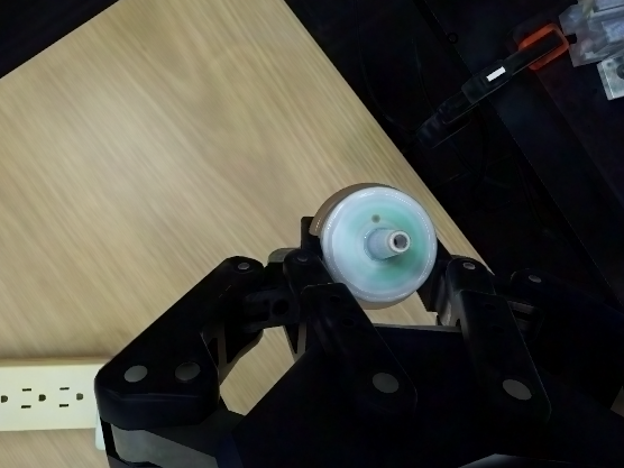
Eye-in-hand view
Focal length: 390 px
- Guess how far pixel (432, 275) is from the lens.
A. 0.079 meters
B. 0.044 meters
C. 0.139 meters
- C. 0.139 meters
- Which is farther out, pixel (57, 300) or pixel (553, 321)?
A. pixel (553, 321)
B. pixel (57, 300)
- B. pixel (57, 300)
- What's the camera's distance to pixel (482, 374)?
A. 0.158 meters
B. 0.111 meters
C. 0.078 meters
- C. 0.078 meters
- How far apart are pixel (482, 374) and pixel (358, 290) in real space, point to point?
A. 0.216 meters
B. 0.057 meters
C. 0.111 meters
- B. 0.057 meters
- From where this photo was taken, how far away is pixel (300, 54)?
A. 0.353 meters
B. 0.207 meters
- A. 0.353 meters
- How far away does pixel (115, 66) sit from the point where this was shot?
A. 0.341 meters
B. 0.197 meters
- A. 0.341 meters
